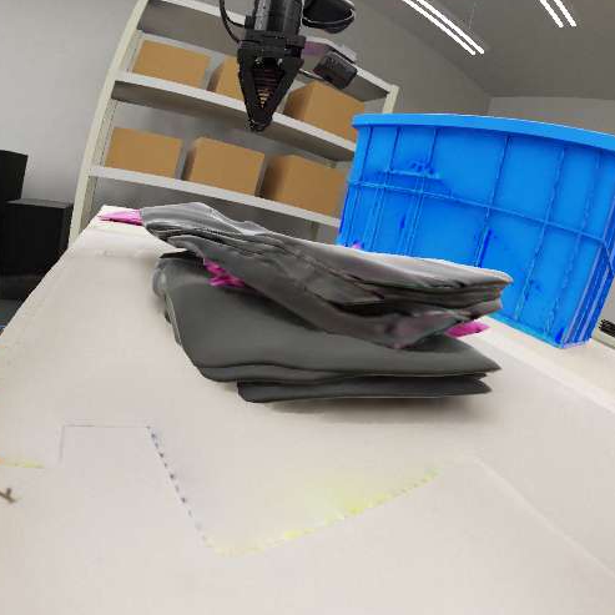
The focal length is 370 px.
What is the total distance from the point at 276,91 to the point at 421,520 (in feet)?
1.228

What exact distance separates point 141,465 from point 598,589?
0.118m

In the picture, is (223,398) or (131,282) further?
(131,282)

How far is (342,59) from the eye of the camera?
0.332m

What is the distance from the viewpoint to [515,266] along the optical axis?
0.473 m

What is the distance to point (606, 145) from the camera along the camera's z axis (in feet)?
1.106

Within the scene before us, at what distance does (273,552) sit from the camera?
0.192 feet

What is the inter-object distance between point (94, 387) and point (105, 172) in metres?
2.112

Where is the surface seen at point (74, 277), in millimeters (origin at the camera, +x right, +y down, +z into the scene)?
(-138, -19, 185)

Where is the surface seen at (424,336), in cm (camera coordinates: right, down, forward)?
(4.3, 1.0, 13.0)

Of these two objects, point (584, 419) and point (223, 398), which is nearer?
point (223, 398)

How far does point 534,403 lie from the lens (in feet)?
0.582

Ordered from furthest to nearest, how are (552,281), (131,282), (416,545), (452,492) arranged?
(552,281), (131,282), (452,492), (416,545)

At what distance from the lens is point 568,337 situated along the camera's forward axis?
0.435m

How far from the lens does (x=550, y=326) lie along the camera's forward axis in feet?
1.411

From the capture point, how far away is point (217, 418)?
9.9 cm

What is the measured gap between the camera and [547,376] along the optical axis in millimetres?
251

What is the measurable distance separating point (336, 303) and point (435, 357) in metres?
0.045

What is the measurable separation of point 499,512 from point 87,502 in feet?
0.337

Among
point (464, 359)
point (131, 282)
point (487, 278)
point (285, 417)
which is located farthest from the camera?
point (131, 282)

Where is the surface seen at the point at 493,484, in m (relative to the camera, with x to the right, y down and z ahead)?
(0.058, 0.055, 0.094)

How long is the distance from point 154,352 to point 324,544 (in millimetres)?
93

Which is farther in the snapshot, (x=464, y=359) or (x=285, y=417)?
(x=464, y=359)
